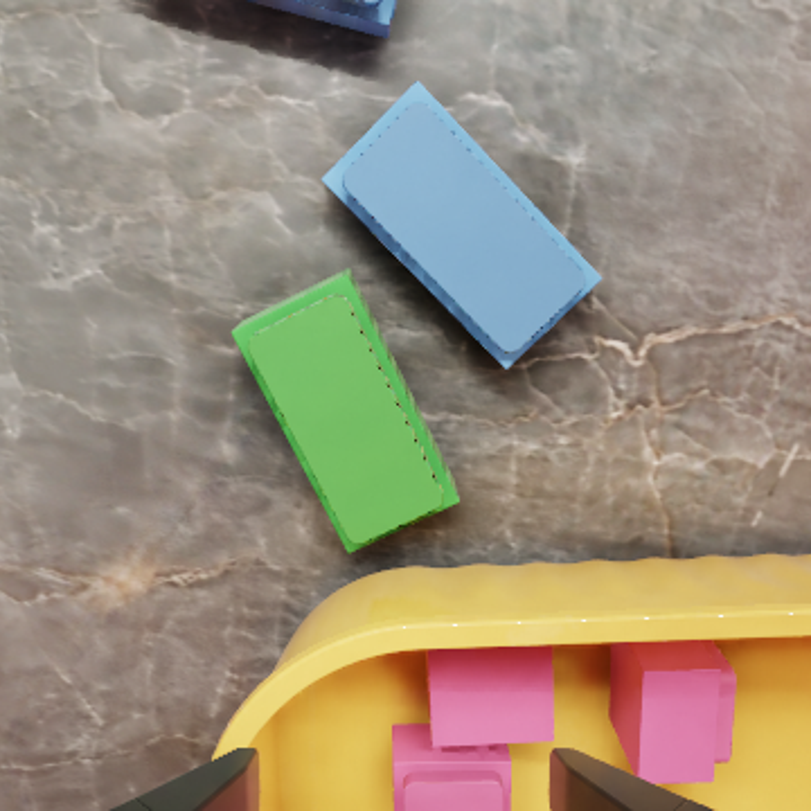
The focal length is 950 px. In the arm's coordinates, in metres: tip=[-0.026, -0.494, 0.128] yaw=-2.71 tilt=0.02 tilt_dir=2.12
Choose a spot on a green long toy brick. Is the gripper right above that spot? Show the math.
Green long toy brick: at (370, 480)
Where the gripper would land: (394, 572)
Error right in the image ≈ -0.007 m
Error up in the image ≈ 0.028 m
Image right, in the arm's axes = (cos(yaw), sin(yaw)) = (cos(-2.71), sin(-2.71)) = (-0.908, -0.418)
Image up, in the arm's axes = (-sin(yaw), cos(yaw)) = (0.418, -0.908)
Move = error right · image right + error up · image up = -0.007 · (-0.908, -0.418) + 0.028 · (0.418, -0.908) = (0.018, -0.022) m
New position = tip + move = (-0.026, -0.494) + (0.018, -0.022) = (-0.008, -0.516) m
Length of the move = √(0.018² + (-0.022)²) = 0.028 m
Lined up (within 0.02 m)? 0.028 ≥ 0.02, so no
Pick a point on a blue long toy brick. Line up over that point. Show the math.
Blue long toy brick: at (444, 208)
Where the gripper would land: (394, 572)
Error right in the image ≈ 0.010 m
Error up in the image ≈ 0.094 m
Image right, in the arm's axes = (cos(yaw), sin(yaw)) = (cos(-2.71), sin(-2.71)) = (-0.908, -0.418)
Image up, in the arm's axes = (-sin(yaw), cos(yaw)) = (0.418, -0.908)
Move = error right · image right + error up · image up = 0.010 · (-0.908, -0.418) + 0.094 · (0.418, -0.908) = (0.030, -0.090) m
New position = tip + move = (-0.026, -0.494) + (0.030, -0.090) = (0.004, -0.584) m
Length of the move = √(0.030² + (-0.090)²) = 0.095 m
Lined up before moving (within 0.02 m)? 0.095 ≥ 0.02, so no
